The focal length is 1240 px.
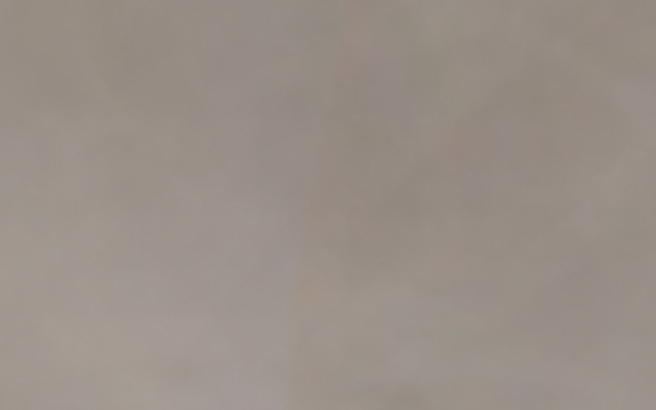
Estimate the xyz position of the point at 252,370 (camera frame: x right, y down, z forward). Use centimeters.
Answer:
(-0.6, 1.3, 10.0)

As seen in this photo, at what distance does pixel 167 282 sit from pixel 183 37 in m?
0.020

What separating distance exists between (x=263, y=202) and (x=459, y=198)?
0.015 m

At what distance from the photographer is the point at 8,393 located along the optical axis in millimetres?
100

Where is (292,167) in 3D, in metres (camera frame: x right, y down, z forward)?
(-0.003, -0.003, 0.091)

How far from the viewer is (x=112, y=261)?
0.094 meters

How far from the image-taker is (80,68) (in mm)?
87

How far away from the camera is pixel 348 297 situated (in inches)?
3.81

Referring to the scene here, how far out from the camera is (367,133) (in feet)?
0.297

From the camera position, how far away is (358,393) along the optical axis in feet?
0.331

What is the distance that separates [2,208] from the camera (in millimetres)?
92

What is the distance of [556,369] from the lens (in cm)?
10.1

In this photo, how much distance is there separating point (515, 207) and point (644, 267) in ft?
0.038

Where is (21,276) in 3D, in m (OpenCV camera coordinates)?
(-0.024, 0.006, 0.095)

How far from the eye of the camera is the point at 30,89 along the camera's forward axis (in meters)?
0.088

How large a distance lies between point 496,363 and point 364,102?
2.5 centimetres
